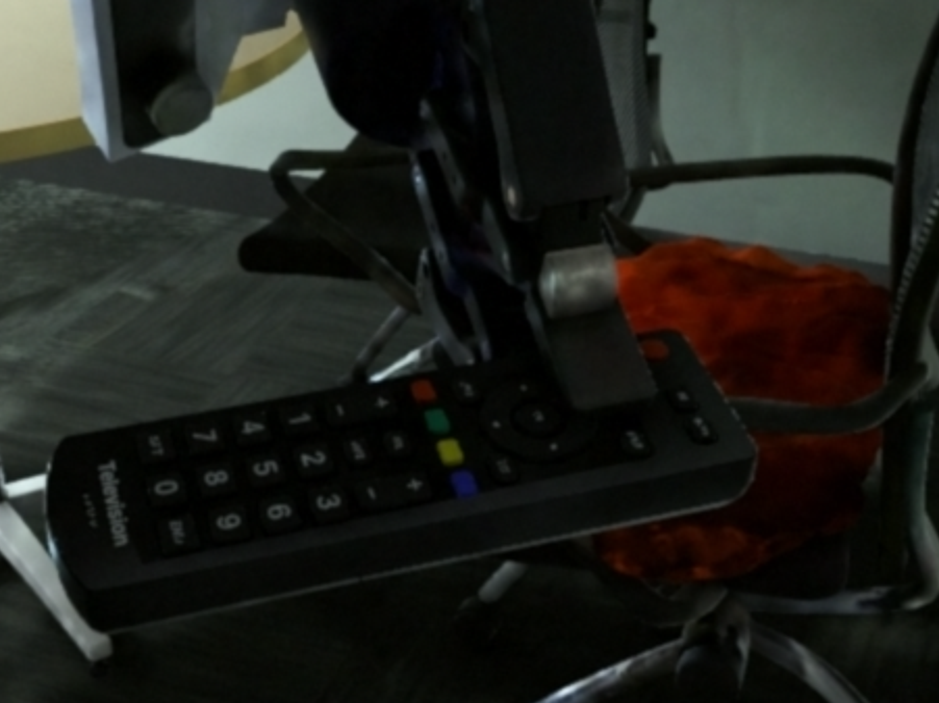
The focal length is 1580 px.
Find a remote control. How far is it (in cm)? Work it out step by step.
Pixel: (459, 477)
Edges: (49, 540), (730, 405)
Apparent size = √((730 − 49)² + (540 − 405)²) = 694 px
Real size ≈ 16.0 cm
Depth = focal length × real size / apparent size = 1580 × 16.0 / 694 = 36.4 cm
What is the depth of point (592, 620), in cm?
196.8
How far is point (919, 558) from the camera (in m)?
1.252
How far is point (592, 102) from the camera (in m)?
0.373
